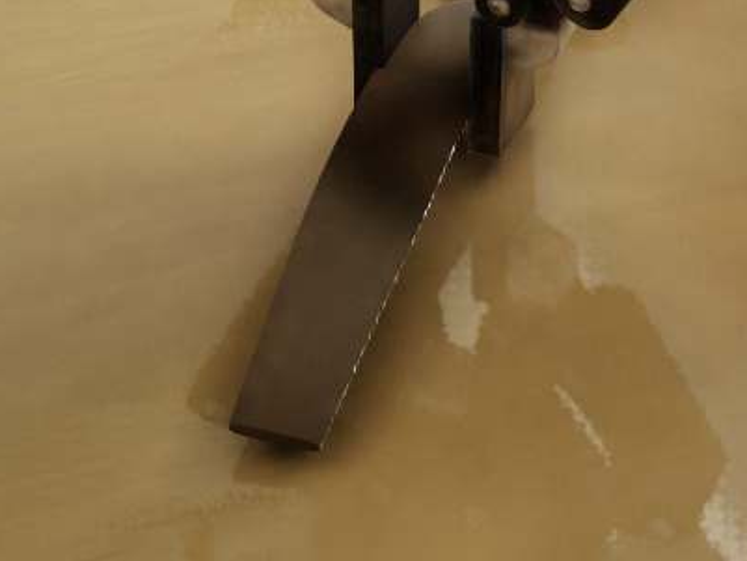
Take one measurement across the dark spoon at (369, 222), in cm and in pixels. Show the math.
Actual size ≈ 2.4 cm
Edge pixels: (311, 196), (413, 242)
Size in pixels = √((413 - 311)² + (242 - 196)²) = 112 px
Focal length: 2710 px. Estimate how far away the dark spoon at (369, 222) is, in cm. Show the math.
Distance = focal length × actual size / size in pixels = 2710 × 2.4 / 112 = 58.1 cm
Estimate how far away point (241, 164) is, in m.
0.601
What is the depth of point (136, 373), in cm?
54.5
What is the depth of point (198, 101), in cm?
61.9
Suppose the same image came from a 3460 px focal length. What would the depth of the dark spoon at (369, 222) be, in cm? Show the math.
Distance = focal length × actual size / size in pixels = 3460 × 2.4 / 112 = 74.1 cm
